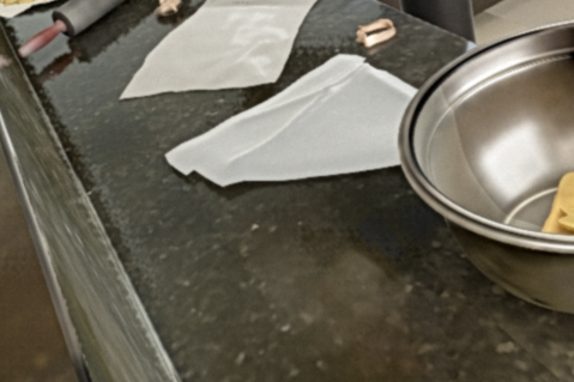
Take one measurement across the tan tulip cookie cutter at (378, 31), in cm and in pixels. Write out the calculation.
Physical span ≈ 5.0 cm
Edges: (357, 38), (394, 27)
Span in the image = √((394 - 357)² + (38 - 27)²) = 39 px
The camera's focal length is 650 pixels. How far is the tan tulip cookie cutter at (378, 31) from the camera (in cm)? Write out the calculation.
Depth = focal length · physical span / span in the image = 650 · 5.0 / 39 = 83.3 cm
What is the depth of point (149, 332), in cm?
54.3
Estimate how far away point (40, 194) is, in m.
0.39
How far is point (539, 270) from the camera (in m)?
0.40
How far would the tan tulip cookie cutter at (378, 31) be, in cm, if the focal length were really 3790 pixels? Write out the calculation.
Depth = focal length · physical span / span in the image = 3790 · 5.0 / 39 = 485.9 cm
